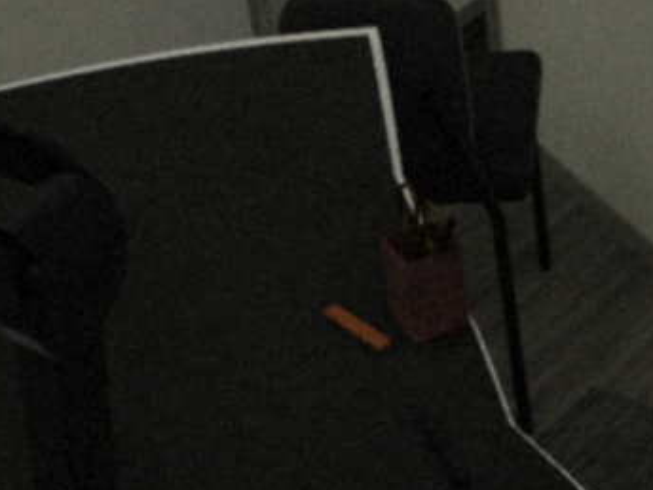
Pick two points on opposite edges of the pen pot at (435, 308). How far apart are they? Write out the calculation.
Real size: about 7.3 cm
Edges: (387, 289), (464, 278)
Size in the image = sqrt((464 - 387)^2 + (289 - 278)^2) = 78 px
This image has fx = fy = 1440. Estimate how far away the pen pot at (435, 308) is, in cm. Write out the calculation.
Depth = focal length * real size / size in the image = 1440 * 7.3 / 78 = 134.8 cm
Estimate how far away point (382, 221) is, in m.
1.471
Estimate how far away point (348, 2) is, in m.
2.053
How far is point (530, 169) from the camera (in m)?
2.171
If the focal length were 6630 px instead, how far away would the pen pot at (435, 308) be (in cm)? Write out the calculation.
Depth = focal length * real size / size in the image = 6630 * 7.3 / 78 = 620.5 cm
